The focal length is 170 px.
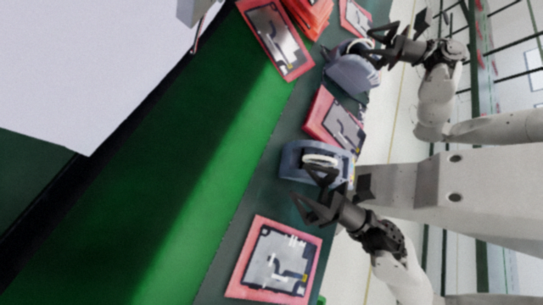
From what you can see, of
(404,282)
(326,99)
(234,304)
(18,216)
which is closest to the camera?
(18,216)

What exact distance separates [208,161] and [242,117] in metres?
0.161

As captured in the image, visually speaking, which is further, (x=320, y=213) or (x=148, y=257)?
(x=148, y=257)

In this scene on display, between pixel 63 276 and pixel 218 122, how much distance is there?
40.5 cm

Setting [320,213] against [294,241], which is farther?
[294,241]

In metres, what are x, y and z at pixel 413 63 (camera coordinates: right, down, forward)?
(0.416, -0.262, 0.500)

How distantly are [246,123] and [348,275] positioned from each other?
6.243 feet

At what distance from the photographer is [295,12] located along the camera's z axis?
0.638m

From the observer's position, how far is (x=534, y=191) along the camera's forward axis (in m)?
0.365

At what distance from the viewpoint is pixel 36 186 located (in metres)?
0.294

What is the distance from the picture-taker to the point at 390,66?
1.672 feet

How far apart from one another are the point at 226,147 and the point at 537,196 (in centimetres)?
69.9

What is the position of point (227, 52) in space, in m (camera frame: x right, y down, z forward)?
(-0.129, -0.297, 0.506)

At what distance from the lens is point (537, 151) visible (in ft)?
1.275

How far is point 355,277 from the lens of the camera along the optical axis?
5.573 feet

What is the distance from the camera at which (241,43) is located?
1.747ft

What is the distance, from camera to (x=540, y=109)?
498 millimetres
